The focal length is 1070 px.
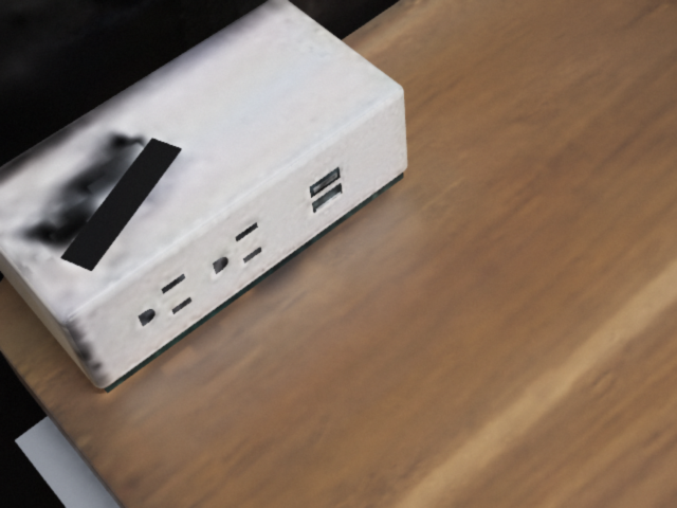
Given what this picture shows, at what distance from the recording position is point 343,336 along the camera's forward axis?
1.210ft

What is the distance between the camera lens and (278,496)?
0.337 metres

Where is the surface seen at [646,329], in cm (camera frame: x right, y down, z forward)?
(10.5, 2.6, 36.2)

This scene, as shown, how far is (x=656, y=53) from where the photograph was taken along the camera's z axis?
0.435m

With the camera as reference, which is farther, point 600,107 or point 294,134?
point 600,107

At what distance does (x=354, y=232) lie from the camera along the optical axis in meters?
0.394

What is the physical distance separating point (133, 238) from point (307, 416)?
0.081m

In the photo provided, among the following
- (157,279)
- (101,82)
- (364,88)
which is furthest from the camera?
(101,82)

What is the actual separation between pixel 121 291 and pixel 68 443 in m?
0.082

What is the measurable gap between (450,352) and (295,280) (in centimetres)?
6.2

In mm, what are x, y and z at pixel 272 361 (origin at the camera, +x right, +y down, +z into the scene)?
(-23, 37, 365)

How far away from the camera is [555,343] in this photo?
0.362 m

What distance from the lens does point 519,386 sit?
353 millimetres

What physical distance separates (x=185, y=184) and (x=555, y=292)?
13.3cm

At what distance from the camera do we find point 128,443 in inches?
13.81

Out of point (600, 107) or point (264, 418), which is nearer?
point (264, 418)

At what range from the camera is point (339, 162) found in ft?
1.205
